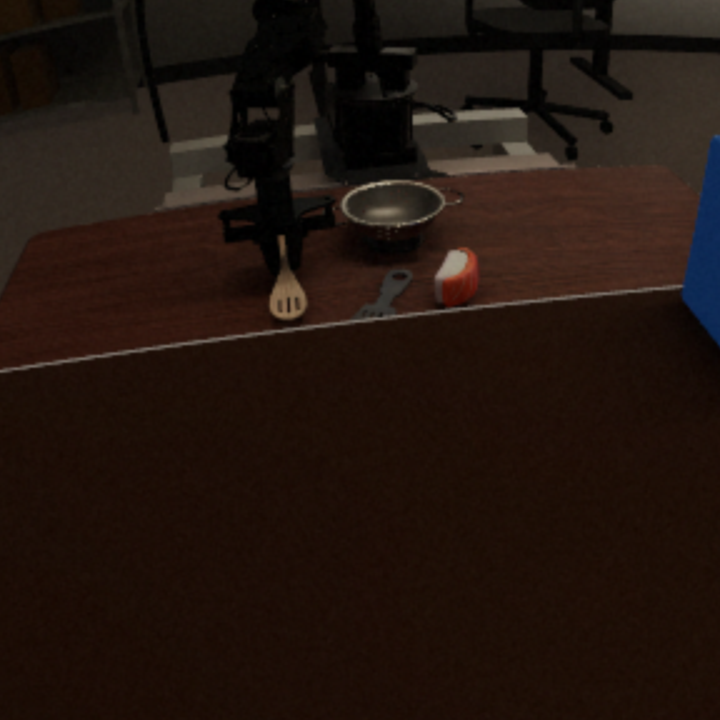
Guess how far the silver colander at (401, 231) is from the lens. Give it in cm.
66.5
How far is the spot at pixel (58, 348) from where the picture was taken in cm?
60.9
Identify whichever of the spot at pixel (286, 98) and the spot at pixel (356, 131) lies farther from the camera.
spot at pixel (356, 131)
Tell me which of the spot at pixel (8, 316) and the spot at pixel (711, 176) sits nearer to the lens.
spot at pixel (711, 176)
distance camera the spot at pixel (83, 286)
Give it in cm.
68.9
Let me know the depth of the spot at pixel (201, 266). Give it in cm.
69.9
What's the as-the-crow-flies distance from the silver colander at (401, 231) to the spot at pixel (58, 348) in cm?
31.5
Please estimate how far the spot at pixel (201, 266) lies from the spot at pixel (286, 98). Give it in cm.
20.1
